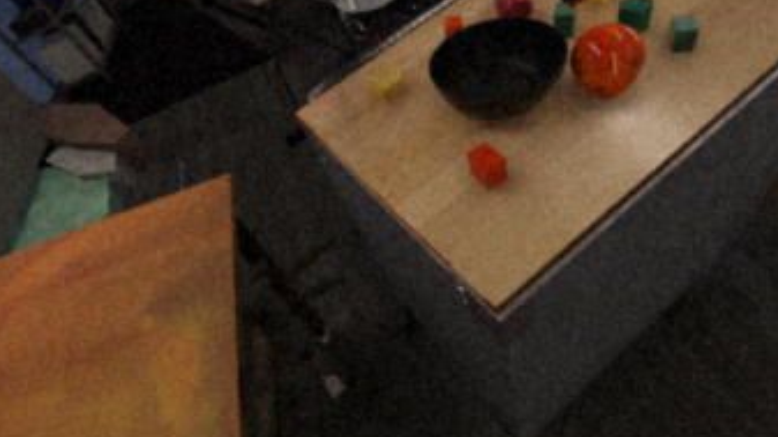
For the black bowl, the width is 6.7 inches.
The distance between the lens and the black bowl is 23.9 inches.
